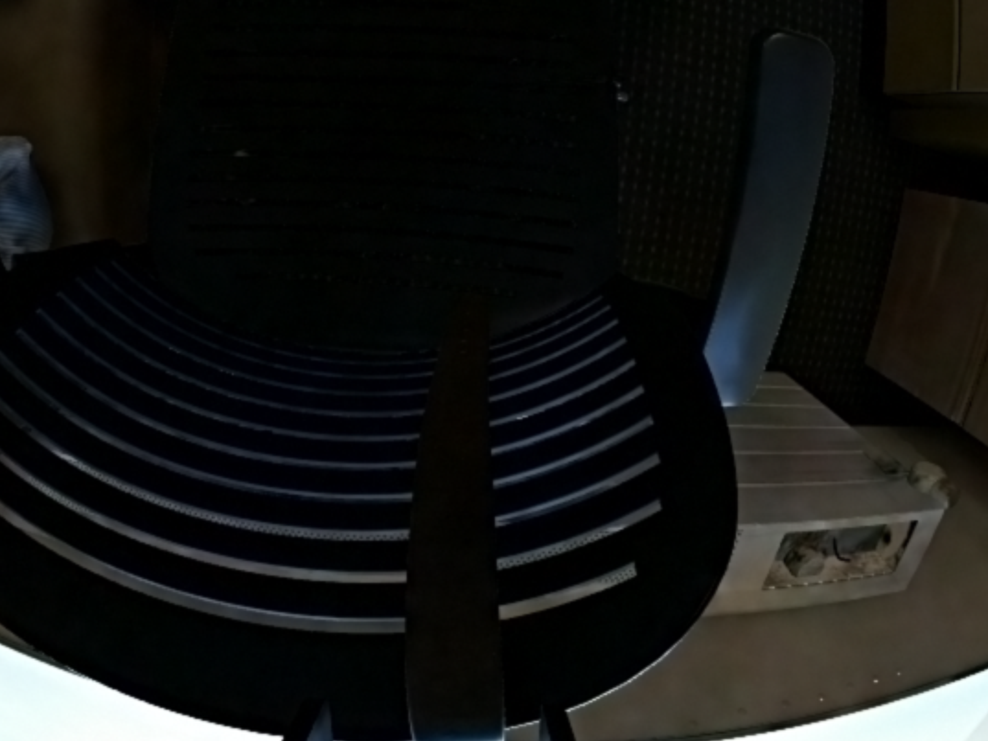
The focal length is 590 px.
1. Distance of the black chair at (633, 328) from the gripper fingertips?
The gap is 0.268 m.
2. on the wrist cam picture how far up or down is pixel (80, 521) from where the fingers aim
Moving 0.023 m up aligns it.
3. In the tool frame, what's the up/down move from the current aim to pixel (598, 504)?
Roughly 0.043 m up.
4. Identify whether pixel (637, 567) is left or right of the gripper in the image.
Going by the photo, right.
